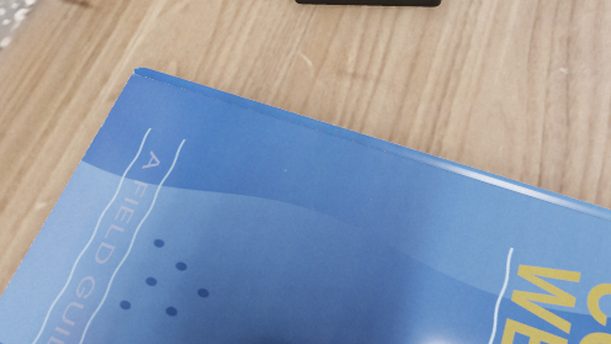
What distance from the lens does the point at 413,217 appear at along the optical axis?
192mm

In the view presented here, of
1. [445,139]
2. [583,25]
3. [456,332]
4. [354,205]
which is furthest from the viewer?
[583,25]

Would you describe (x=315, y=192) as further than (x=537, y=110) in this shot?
No

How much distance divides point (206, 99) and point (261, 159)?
1.49 inches

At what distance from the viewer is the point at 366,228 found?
0.19 meters

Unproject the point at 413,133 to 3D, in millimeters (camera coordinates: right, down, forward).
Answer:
(49, -17, 234)

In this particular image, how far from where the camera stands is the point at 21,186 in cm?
23.3

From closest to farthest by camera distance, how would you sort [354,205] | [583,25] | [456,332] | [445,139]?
[456,332]
[354,205]
[445,139]
[583,25]

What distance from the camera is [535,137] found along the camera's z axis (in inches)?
9.07

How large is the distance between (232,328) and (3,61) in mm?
192

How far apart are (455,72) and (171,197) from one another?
0.14m

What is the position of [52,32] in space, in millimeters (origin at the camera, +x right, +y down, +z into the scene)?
(-133, -73, 271)

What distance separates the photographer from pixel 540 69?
9.66 inches

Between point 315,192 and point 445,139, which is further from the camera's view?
point 445,139

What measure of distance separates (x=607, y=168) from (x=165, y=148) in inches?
7.34

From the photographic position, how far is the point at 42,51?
0.27m

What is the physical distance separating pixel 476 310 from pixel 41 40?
0.808ft

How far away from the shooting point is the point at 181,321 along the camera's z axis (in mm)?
181

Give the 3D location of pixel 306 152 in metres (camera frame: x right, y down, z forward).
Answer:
(0.000, -0.008, 0.206)

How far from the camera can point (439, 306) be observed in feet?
0.58

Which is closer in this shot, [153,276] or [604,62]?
[153,276]

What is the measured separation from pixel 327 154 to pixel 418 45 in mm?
88

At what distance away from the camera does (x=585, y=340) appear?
6.74 inches
